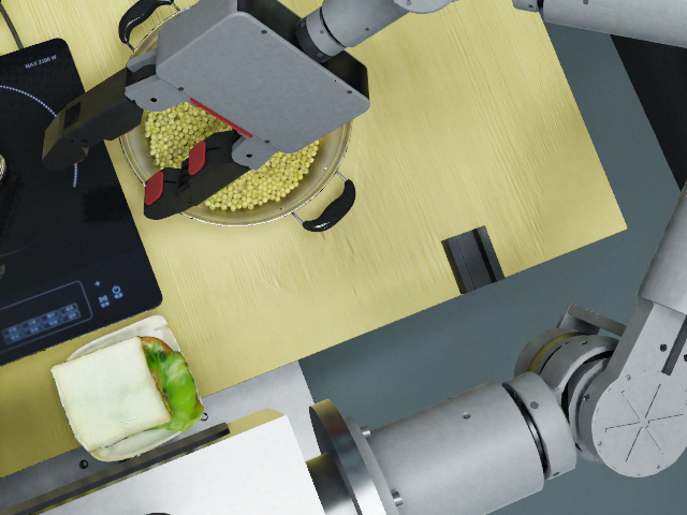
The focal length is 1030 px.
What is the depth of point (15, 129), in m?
1.200
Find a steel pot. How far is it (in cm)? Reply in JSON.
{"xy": [331, 216], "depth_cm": 120.8}
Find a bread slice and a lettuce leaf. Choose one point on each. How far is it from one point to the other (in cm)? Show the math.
Bread slice: pixel (91, 387), depth ≈ 119.0 cm
Lettuce leaf: pixel (184, 398), depth ≈ 120.0 cm
Offset across the image ≈ 10.6 cm
Depth offset = 120.0 - 119.0 = 1.0 cm
Straight-line distance = sqrt(offset across the image^2 + depth offset^2) = sqrt(10.6^2 + 1.0^2) = 10.6 cm
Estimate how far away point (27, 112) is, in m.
1.204
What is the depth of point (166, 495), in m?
0.689
